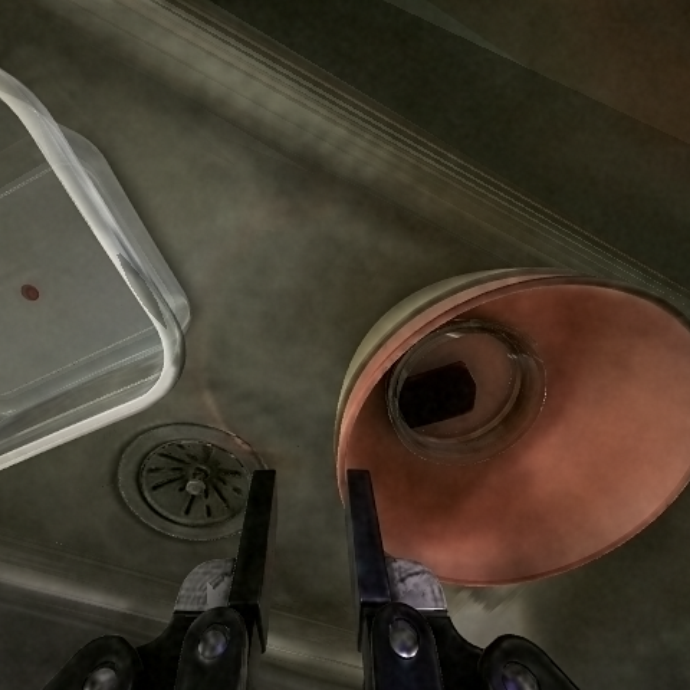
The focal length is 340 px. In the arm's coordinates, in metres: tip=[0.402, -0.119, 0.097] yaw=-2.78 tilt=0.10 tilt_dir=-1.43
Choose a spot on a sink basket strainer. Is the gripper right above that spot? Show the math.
Sink basket strainer: at (174, 489)
Spot straight below the gripper: (308, 350)
Offset right in the image ≈ -0.108 m
Offset up in the image ≈ -0.126 m
Image right, in the arm's axes = (cos(yaw), sin(yaw)) = (cos(-2.78), sin(-2.78)) = (-0.935, -0.354)
Image up, in the arm's axes = (-sin(yaw), cos(yaw)) = (0.354, -0.935)
Move = offset right · image right + offset up · image up = -0.108 · (-0.935, -0.354) + (-0.126) · (0.354, -0.935) = (0.056, 0.156) m
Target = tip + move = (0.402, -0.119) + (0.056, 0.156) = (0.458, 0.037) m
Length of the move = √(0.056² + 0.156²) = 0.166 m
Lined up (within 0.02 m)? 0.166 ≥ 0.02, so no
